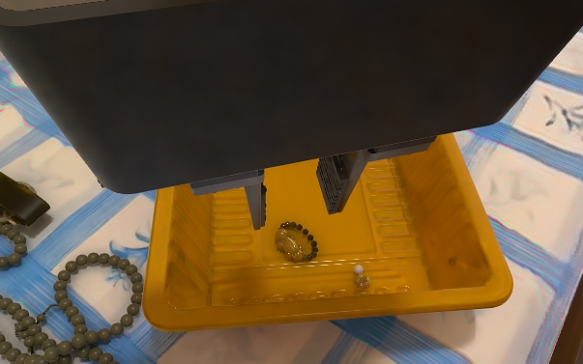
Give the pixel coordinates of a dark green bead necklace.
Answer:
(30, 363)

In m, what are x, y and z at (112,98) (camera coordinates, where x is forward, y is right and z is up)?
(0.104, -0.039, 0.018)

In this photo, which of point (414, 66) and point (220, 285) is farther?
point (220, 285)

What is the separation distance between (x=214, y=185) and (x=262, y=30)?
75mm

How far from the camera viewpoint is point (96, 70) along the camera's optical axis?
0.095 m

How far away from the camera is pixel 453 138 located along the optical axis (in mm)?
351

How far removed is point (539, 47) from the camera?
12.8 centimetres

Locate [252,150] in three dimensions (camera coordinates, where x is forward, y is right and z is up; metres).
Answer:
(0.140, -0.011, 0.009)

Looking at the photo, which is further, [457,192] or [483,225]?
[457,192]

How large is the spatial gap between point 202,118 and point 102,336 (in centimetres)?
24.7

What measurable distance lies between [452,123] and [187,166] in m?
0.088

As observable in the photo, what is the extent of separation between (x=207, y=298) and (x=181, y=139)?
0.746 feet

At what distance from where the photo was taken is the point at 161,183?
5.71 inches

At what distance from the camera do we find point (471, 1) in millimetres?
104

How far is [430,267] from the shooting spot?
0.344 m

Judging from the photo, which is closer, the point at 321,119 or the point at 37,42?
the point at 37,42

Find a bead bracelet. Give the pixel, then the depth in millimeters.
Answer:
[287,239], 352 millimeters

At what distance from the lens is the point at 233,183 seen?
6.41 inches

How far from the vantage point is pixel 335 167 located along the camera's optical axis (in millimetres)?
204
